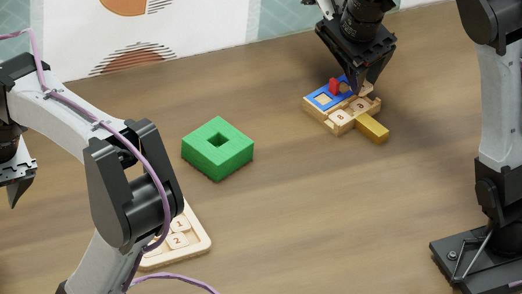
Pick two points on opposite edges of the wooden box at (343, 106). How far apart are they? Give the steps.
Physical size ~ 13.5 cm
Endpoints: (317, 89), (388, 138)
Size in pixels = sqrt((388 - 317)**2 + (138 - 89)**2) = 86 px
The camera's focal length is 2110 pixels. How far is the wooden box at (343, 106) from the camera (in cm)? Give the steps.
Distance from the camera = focal length * physical size / size in pixels = 2110 * 13.5 / 86 = 331.2 cm
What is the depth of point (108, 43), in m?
3.17
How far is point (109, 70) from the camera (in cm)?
320.7
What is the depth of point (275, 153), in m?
3.10
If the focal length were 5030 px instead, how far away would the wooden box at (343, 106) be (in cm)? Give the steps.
Distance from the camera = focal length * physical size / size in pixels = 5030 * 13.5 / 86 = 789.6 cm
